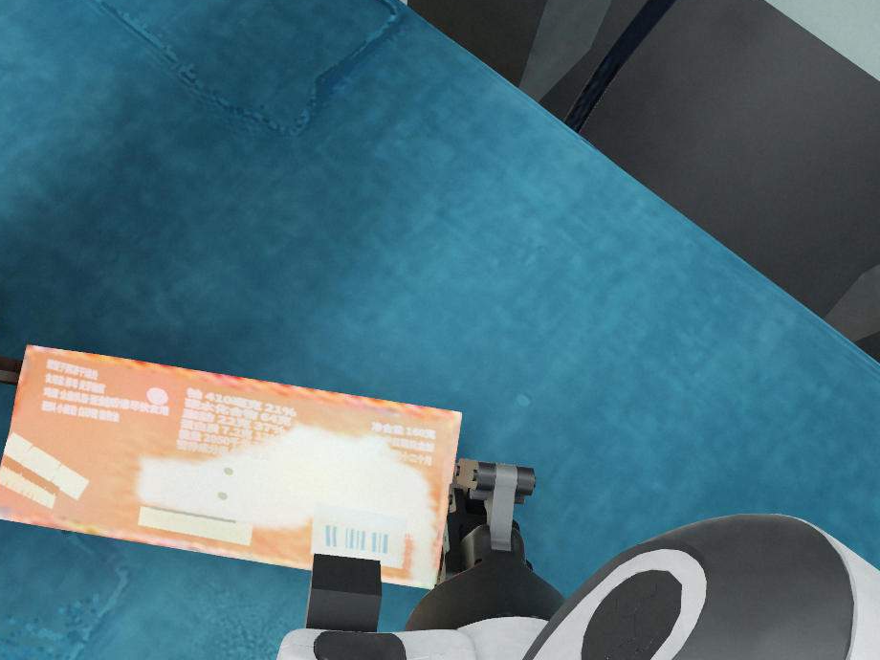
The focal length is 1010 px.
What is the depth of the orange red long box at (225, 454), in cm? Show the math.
True span ≈ 8.9 cm
Opposite edges: (210, 553), (238, 376)
Span in the image = sqrt((238 - 210)^2 + (553 - 376)^2) = 179 px
Depth = focal length * true span / span in the image = 1010 * 8.9 / 179 = 50.2 cm
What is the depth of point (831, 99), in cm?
133.1
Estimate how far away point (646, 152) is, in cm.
130.8
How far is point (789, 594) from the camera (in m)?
0.23
